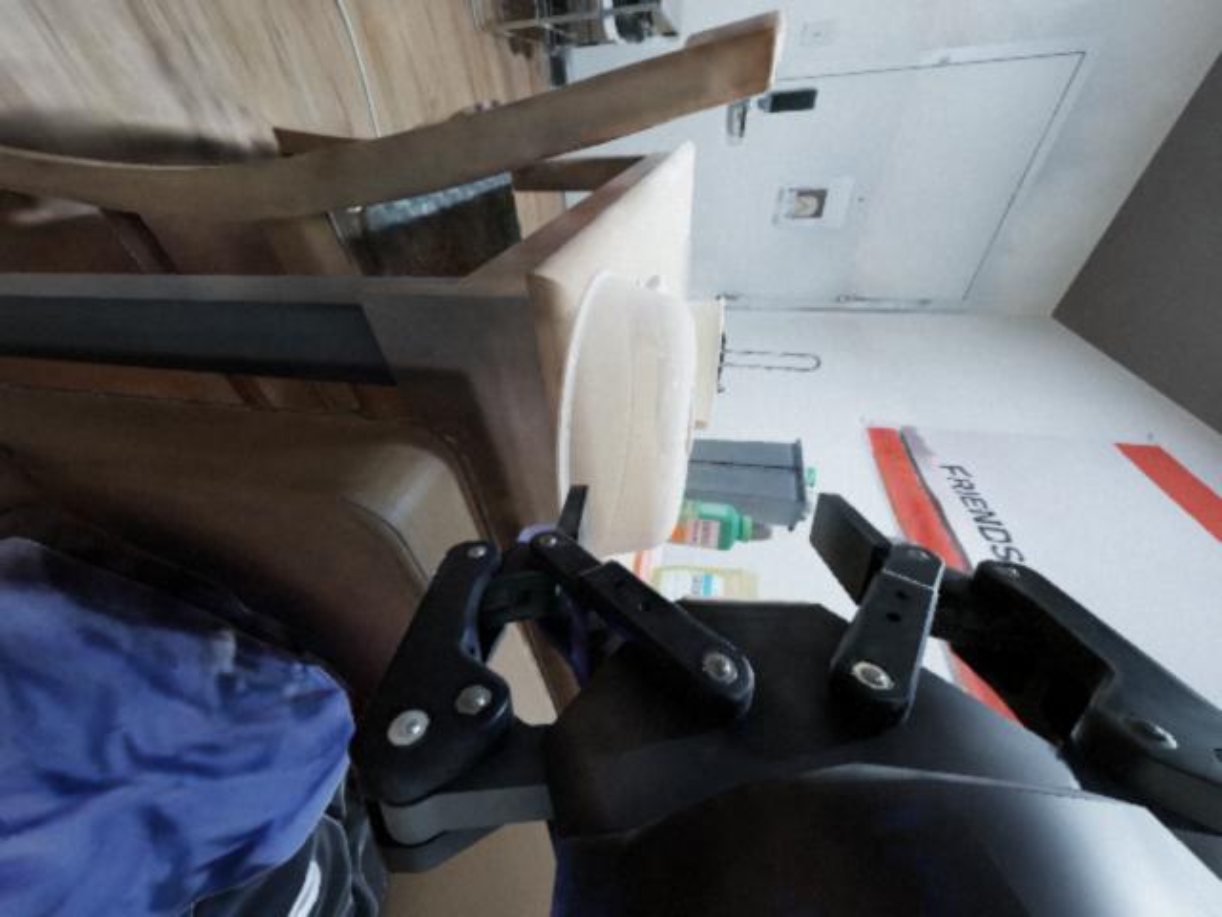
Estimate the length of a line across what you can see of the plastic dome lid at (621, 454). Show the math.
Real size ≈ 16.4 cm
Endpoints: (612, 555), (639, 284)
Size in the image = √((639 − 612)² + (555 − 284)²) = 272 px
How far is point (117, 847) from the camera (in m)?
0.19
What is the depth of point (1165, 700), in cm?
7.0
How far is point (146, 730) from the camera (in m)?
0.21
